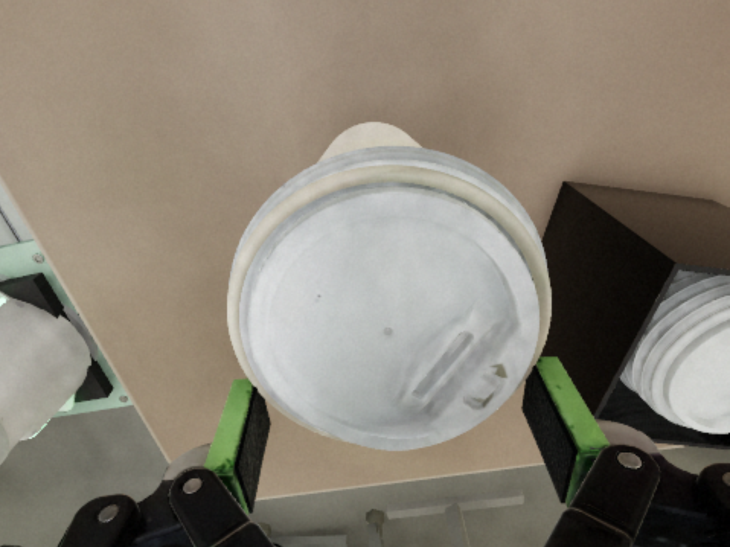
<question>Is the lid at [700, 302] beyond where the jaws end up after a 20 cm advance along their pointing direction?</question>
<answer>nope</answer>
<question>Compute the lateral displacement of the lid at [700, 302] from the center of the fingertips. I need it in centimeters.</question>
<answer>right 16.8</answer>
